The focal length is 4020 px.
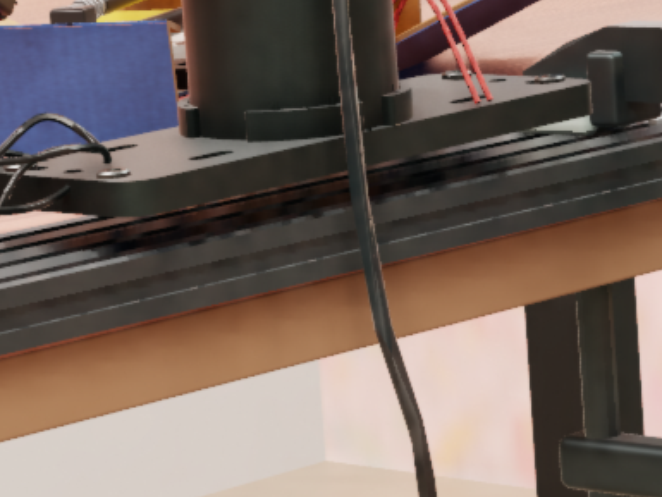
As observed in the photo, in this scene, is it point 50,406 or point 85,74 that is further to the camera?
point 85,74

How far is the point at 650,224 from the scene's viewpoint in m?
1.282

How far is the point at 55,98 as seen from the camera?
146.4 centimetres

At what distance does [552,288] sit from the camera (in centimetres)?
125.0

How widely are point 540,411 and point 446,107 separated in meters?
1.255

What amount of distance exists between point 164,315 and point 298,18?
10.1 cm

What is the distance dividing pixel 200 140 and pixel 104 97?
0.284 m

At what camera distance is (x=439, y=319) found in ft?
3.982

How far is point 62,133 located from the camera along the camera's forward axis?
1467mm

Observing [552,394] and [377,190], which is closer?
[377,190]

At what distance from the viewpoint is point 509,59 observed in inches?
66.08

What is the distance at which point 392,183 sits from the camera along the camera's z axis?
48.08 inches

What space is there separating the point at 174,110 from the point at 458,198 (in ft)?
0.868

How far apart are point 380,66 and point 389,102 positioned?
0.011m

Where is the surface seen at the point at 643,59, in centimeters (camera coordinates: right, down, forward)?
(9.9, -6.0, 127.2)

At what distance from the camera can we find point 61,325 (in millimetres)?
1095

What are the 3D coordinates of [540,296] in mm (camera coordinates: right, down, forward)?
(65, 15, 1246)

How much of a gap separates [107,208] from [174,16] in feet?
1.430

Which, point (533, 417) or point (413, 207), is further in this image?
point (533, 417)

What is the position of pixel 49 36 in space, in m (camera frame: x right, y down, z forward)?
(-0.102, -0.077, 1.458)

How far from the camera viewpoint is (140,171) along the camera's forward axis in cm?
112.5

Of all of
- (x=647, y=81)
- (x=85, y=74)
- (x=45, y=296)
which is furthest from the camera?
(x=85, y=74)

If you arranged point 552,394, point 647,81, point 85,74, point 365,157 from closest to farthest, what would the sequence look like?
point 365,157 → point 647,81 → point 85,74 → point 552,394
